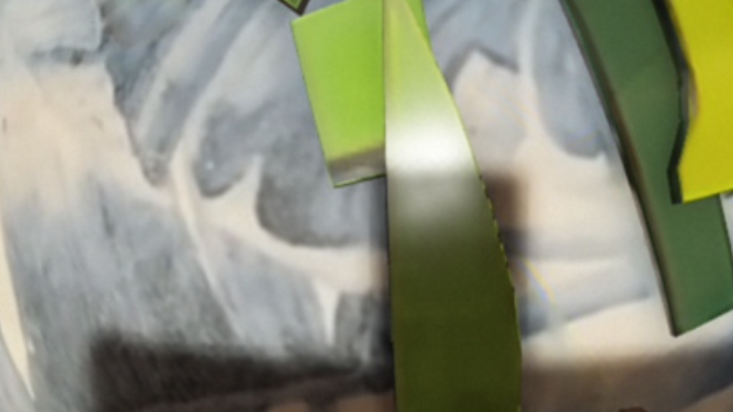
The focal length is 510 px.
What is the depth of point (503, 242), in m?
0.093
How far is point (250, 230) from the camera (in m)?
0.094
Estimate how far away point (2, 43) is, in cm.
10.2
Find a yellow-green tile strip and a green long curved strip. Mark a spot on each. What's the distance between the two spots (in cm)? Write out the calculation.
Yellow-green tile strip: at (717, 144), depth ≈ 8.7 cm
Green long curved strip: at (447, 258), depth ≈ 8.5 cm
Gap across the image ≈ 5.5 cm
Depth gap = 8.7 − 8.5 = 0.2 cm
Total distance = √(gap across the image² + depth gap²) = √(5.5² + 0.2²) = 5.5 cm
